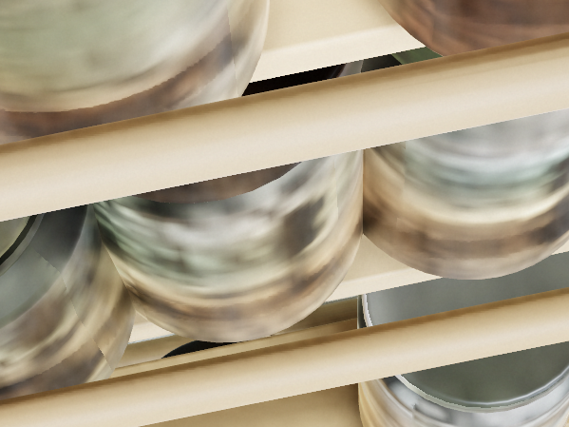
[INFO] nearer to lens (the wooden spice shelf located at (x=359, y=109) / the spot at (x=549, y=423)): the wooden spice shelf located at (x=359, y=109)
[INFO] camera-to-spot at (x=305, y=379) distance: 42.7 cm
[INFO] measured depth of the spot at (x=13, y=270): 38.8 cm
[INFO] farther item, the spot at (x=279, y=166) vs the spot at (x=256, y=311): the spot at (x=256, y=311)
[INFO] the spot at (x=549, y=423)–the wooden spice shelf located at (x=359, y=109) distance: 26.2 cm
